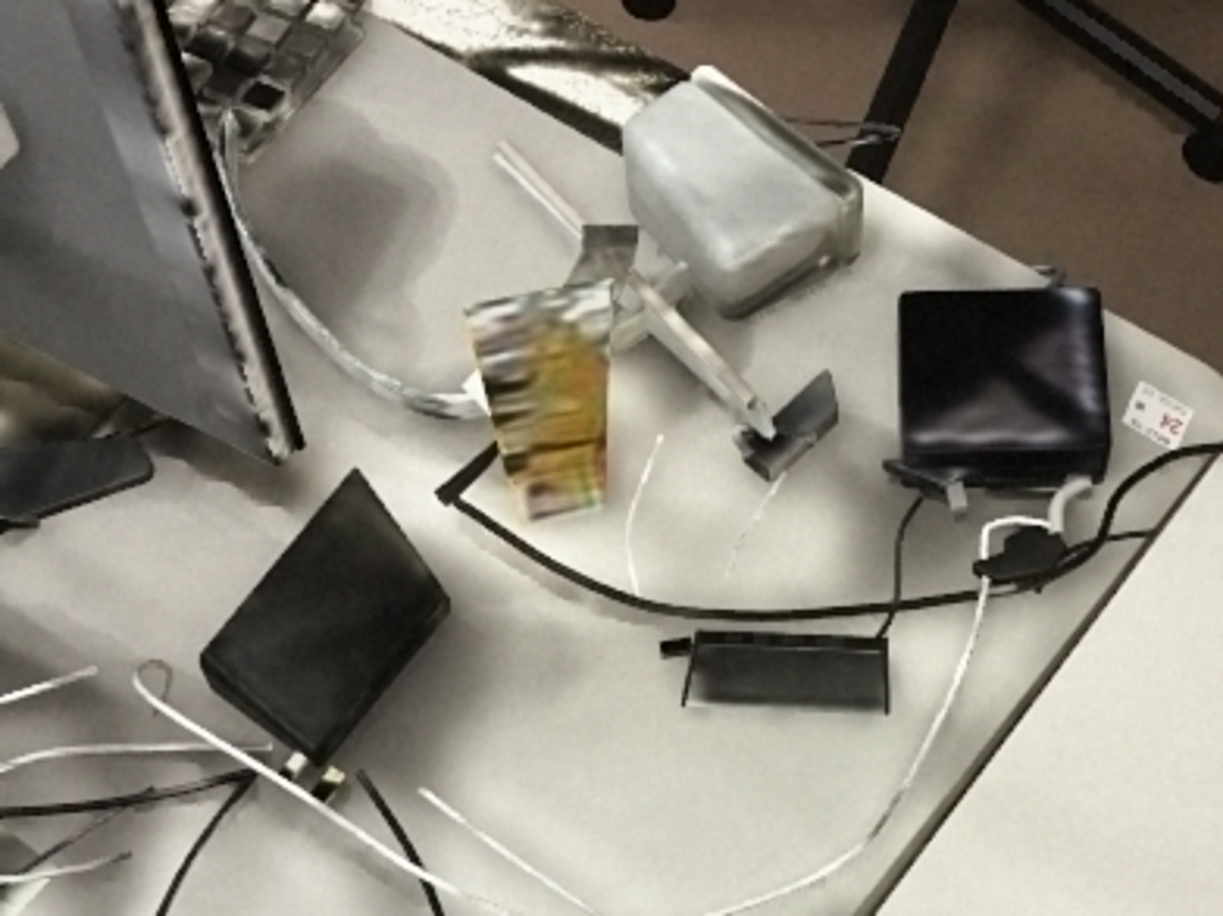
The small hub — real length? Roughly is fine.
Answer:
0.1 m
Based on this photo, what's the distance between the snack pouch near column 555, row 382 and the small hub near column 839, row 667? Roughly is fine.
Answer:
0.2 m
